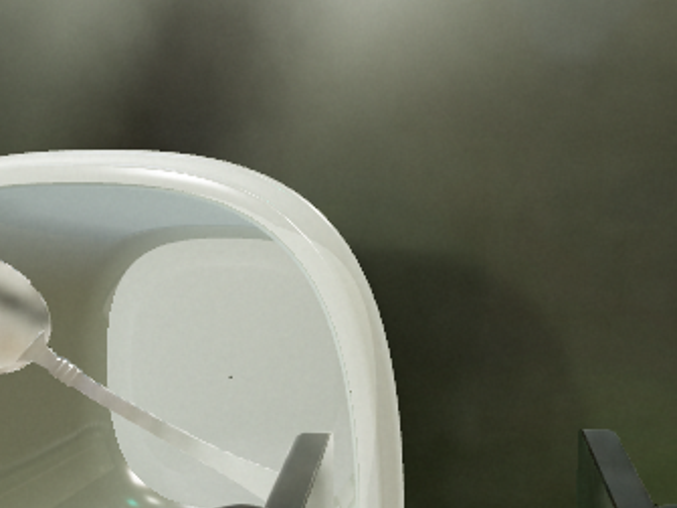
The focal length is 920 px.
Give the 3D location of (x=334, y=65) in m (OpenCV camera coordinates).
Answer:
(-0.001, -0.064, 0.310)

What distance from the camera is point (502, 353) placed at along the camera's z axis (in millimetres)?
305

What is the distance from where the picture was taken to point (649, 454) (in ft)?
0.964

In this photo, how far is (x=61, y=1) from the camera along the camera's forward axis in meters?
0.342

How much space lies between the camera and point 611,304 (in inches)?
11.46

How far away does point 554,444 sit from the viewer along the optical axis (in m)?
0.304

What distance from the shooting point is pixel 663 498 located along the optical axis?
11.59 inches

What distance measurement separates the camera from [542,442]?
1.000ft

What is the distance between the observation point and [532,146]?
0.958ft

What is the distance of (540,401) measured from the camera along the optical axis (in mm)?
303
